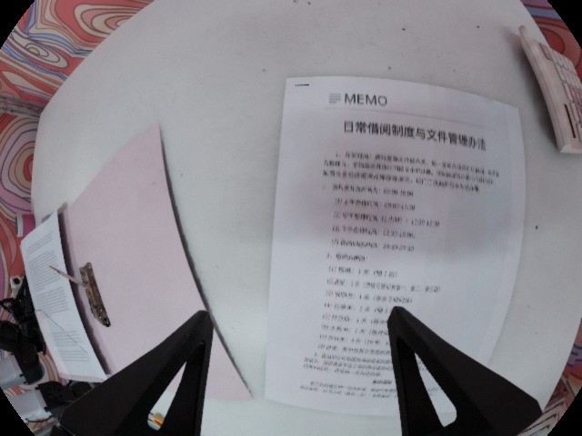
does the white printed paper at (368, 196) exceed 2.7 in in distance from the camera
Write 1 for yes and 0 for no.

1

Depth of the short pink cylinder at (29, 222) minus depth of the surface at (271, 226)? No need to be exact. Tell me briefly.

The gap is 6 in.

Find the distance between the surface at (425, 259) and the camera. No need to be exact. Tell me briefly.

The surface at (425, 259) sits about 6 in away.

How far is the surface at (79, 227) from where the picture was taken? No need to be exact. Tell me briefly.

The surface at (79, 227) sits about 10 in away.

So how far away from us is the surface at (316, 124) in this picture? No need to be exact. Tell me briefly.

Close to 6 in.

